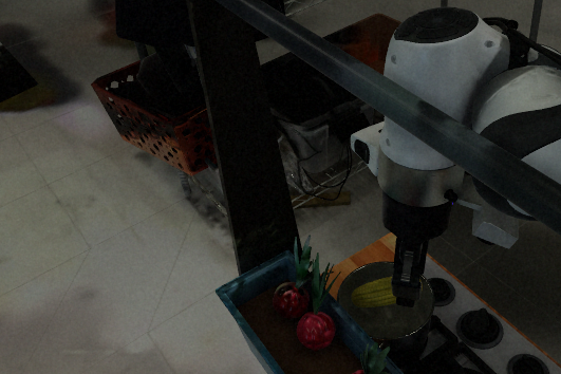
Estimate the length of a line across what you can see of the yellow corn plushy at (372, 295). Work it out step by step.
True span: about 3.1 cm
Edges: (370, 282), (375, 307)
Span in the image = sqrt((375 - 370)^2 + (307 - 282)^2) = 25 px
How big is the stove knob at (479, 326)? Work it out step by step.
True span: about 4.7 cm
Edges: (467, 313), (492, 341)
Span in the image = sqrt((492 - 467)^2 + (341 - 313)^2) = 38 px
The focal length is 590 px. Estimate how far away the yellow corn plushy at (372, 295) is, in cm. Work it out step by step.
Distance = focal length * true span / span in the image = 590 * 3.1 / 25 = 73.2 cm
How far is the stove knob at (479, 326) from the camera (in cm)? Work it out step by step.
Distance = focal length * true span / span in the image = 590 * 4.7 / 38 = 73.0 cm
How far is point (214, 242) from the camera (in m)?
1.771
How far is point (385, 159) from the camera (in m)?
0.577
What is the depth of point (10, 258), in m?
1.797
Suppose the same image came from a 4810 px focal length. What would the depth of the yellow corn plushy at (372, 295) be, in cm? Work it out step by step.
Distance = focal length * true span / span in the image = 4810 * 3.1 / 25 = 596.4 cm
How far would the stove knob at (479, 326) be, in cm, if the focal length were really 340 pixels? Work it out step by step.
Distance = focal length * true span / span in the image = 340 * 4.7 / 38 = 42.1 cm
